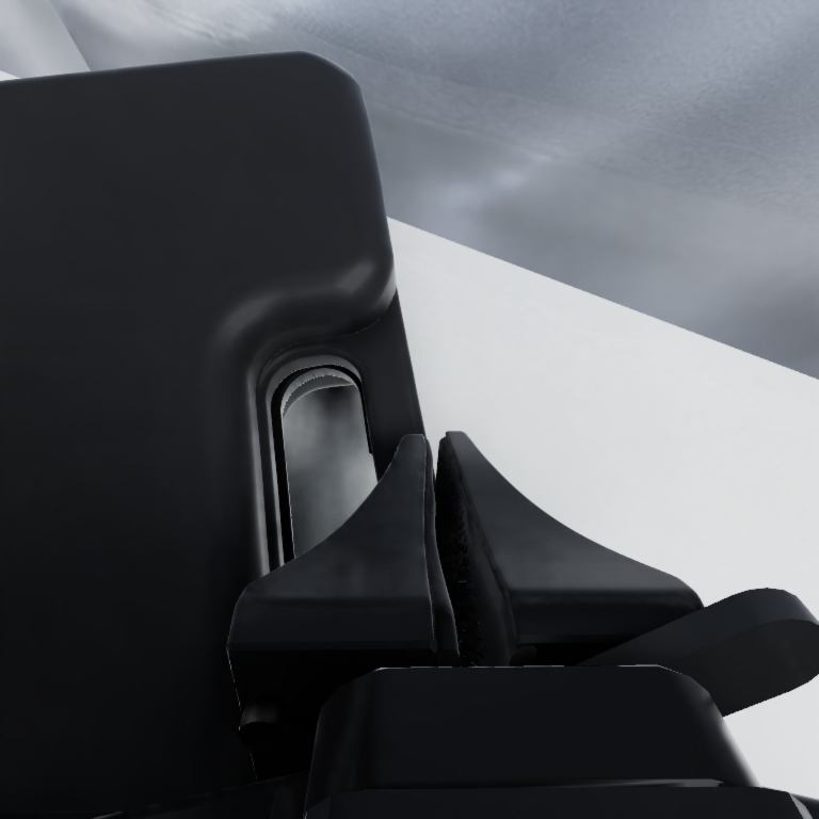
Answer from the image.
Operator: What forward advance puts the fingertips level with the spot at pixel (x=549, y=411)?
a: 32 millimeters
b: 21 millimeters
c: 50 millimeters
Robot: c
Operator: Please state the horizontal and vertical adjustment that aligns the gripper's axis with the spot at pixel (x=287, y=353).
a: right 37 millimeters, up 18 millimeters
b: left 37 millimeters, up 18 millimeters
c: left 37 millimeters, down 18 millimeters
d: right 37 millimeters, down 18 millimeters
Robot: b
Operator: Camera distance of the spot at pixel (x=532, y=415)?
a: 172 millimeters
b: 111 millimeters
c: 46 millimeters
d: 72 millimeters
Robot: a
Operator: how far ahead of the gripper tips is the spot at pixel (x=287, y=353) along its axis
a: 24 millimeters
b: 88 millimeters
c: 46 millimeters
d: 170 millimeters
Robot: a
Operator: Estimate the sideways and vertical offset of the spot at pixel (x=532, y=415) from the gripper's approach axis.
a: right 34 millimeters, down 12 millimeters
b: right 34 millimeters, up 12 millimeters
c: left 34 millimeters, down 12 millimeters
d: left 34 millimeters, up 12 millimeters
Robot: a
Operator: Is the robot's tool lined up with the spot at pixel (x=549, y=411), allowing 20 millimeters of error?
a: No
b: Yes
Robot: a
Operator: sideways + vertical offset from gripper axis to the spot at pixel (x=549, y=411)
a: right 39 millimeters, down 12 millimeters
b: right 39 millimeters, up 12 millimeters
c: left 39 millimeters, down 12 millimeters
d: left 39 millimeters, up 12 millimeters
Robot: a
